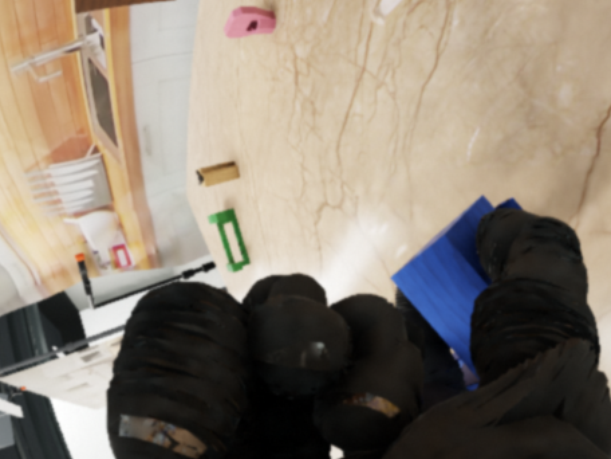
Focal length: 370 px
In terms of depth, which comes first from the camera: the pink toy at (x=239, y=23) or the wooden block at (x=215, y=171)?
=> Going with the pink toy.
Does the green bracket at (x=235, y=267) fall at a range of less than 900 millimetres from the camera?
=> Yep
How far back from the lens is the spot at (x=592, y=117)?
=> Close to 120 millimetres.
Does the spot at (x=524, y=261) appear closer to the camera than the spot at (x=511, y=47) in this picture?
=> Yep
